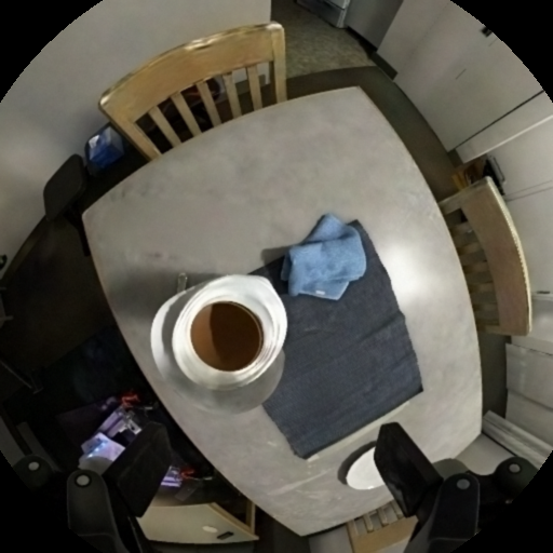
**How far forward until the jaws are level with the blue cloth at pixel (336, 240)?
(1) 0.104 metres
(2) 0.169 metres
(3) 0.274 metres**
(3)

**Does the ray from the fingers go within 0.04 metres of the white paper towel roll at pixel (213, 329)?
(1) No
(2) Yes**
(1)

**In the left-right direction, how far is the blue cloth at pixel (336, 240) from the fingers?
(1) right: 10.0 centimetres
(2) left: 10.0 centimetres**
(1)

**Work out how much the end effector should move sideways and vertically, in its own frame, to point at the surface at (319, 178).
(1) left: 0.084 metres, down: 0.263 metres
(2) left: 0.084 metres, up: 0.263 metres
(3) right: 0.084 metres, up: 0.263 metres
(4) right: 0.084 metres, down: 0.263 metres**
(3)

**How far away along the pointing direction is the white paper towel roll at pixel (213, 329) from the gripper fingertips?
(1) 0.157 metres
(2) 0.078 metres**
(2)

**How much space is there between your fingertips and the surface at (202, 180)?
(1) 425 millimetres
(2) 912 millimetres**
(1)

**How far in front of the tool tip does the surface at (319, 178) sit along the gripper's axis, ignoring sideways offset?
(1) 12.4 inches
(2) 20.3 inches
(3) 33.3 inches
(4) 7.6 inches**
(1)

